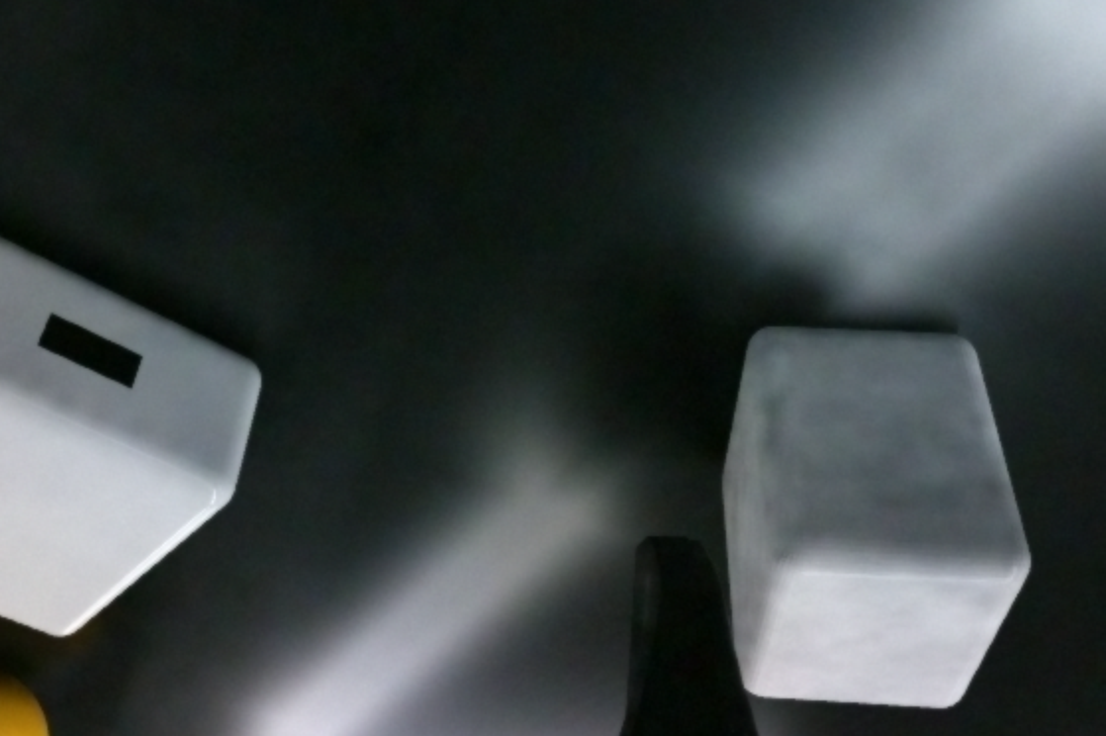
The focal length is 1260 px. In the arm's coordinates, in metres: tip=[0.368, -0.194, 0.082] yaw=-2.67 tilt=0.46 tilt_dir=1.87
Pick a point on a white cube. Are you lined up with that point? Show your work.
White cube: pixel (899, 580)
Where the gripper would land: (875, 273)
Gap right in the picture ≈ 0.000 m
Gap up in the picture ≈ -0.011 m
Picture right, in the arm's axes = (cos(yaw), sin(yaw)) = (cos(-2.67), sin(-2.67)) = (-0.891, -0.454)
Picture up, in the arm's axes = (-sin(yaw), cos(yaw)) = (0.454, -0.891)
Move = gap right * picture right + gap up * picture up = 0.000 * (-0.891, -0.454) + (-0.011) * (0.454, -0.891) = (-0.005, 0.010) m
Target = tip + move = (0.368, -0.194) + (-0.005, 0.010) = (0.363, -0.184) m
Length of the move = sqrt((-0.005)^2 + 0.010^2) = 0.011 m
Lined up (within 0.02 m)? 0.011 < 0.02, so yes
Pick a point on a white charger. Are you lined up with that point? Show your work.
White charger: pixel (30, 511)
Where the gripper would land: (875, 273)
Gap right in the picture ≈ -0.101 m
Gap up in the picture ≈ -0.029 m
Picture right, in the arm's axes = (cos(yaw), sin(yaw)) = (cos(-2.67), sin(-2.67)) = (-0.891, -0.454)
Picture up, in the arm's axes = (-sin(yaw), cos(yaw)) = (0.454, -0.891)
Move = gap right * picture right + gap up * picture up = -0.101 * (-0.891, -0.454) + (-0.029) * (0.454, -0.891) = (0.077, 0.072) m
Target = tip + move = (0.368, -0.194) + (0.077, 0.072) = (0.445, -0.122) m
Length of the move = sqrt(0.077^2 + 0.072^2) = 0.105 m
Lined up (within 0.02 m)? 0.105 >= 0.02, so no
